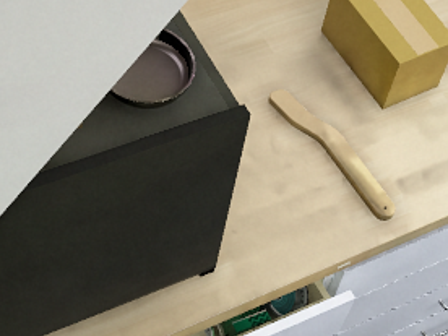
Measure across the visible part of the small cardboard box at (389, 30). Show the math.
Real size ~ 18.2 cm
Opposite edges: (347, 64), (426, 3)
Apparent size = sqrt((426 - 347)**2 + (64 - 3)**2) = 100 px
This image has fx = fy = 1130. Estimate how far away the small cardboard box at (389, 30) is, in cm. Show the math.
Depth = focal length * real size / apparent size = 1130 * 18.2 / 100 = 205.7 cm
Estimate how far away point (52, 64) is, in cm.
109.3
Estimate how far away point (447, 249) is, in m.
2.155
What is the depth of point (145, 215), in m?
1.599
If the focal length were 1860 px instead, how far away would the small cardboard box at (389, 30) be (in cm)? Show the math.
Depth = focal length * real size / apparent size = 1860 * 18.2 / 100 = 338.5 cm
